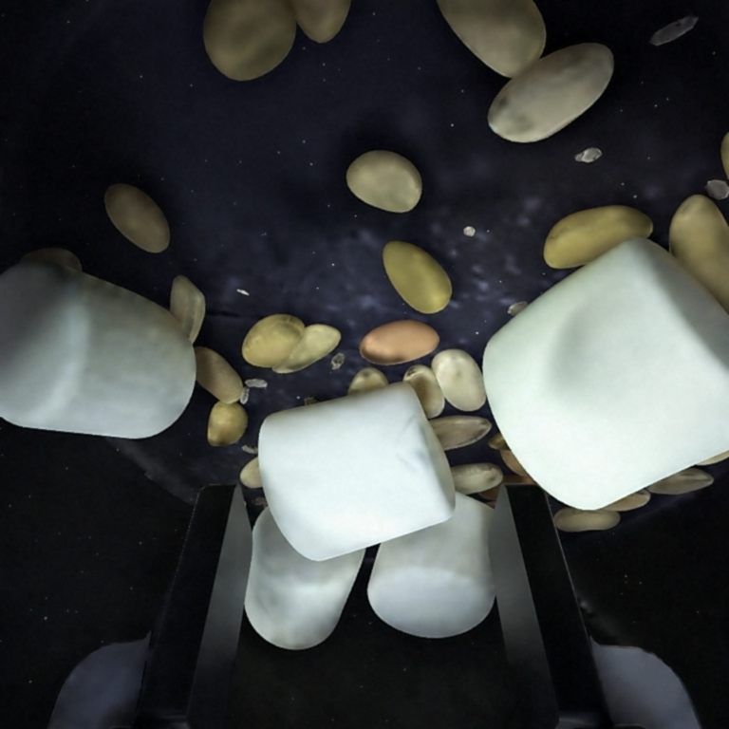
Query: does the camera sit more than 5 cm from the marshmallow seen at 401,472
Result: Yes.
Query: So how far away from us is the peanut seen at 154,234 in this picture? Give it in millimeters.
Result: About 87 mm from the camera.
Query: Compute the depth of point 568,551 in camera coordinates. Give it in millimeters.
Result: 142 mm, roughly.
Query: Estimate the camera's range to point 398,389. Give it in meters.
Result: Roughly 0.099 m from the viewpoint.
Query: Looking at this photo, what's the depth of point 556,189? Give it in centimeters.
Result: The camera is 8.2 cm from point 556,189.
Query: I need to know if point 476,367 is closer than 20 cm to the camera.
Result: Yes.
